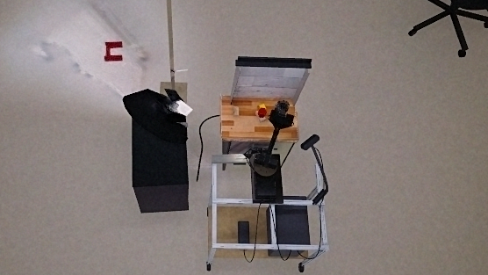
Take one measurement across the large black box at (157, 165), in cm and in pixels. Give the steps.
Actual span ≈ 28.0 cm
Endpoints: (131, 165), (187, 165)
Span in pixels = 187 - 131 = 56 px
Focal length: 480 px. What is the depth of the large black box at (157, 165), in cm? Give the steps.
Distance from the camera = focal length * actual span / span in pixels = 480 * 28.0 / 56 = 240.0 cm
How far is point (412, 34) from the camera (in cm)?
346.1
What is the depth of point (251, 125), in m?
2.516
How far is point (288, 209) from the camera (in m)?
2.392
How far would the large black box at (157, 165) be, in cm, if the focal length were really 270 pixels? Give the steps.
Distance from the camera = focal length * actual span / span in pixels = 270 * 28.0 / 56 = 135.0 cm
